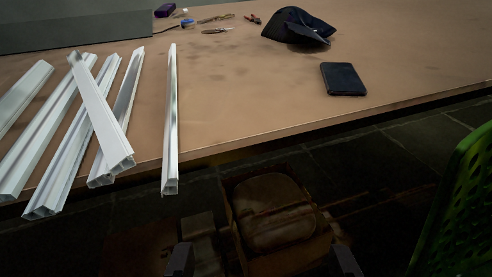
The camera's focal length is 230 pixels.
Q: How far left/right must the TCP travel to sit in line with the white profile @ (53, 201)?
A: left 9 inches
Q: gripper to the surface at (442, 236): go left or go right?
A: right
Q: Left or right: where is the surface at (175, 189) relative to the jaws?
A: left
